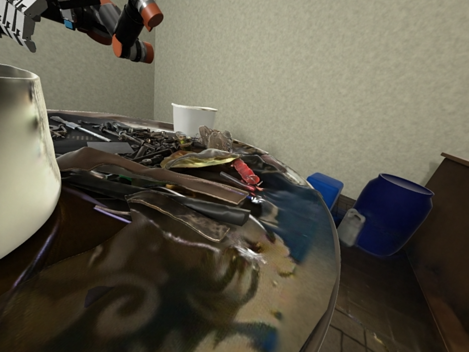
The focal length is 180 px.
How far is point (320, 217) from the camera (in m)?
0.221
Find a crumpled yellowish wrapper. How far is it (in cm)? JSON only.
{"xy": [193, 160], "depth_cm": 28.7}
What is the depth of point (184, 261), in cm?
13.4
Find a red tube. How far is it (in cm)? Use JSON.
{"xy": [250, 178], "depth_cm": 22.9}
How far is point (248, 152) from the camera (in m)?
0.432
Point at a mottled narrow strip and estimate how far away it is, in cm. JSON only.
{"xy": [206, 225], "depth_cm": 15.2}
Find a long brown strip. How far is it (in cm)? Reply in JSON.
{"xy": [80, 159], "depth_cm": 17.9}
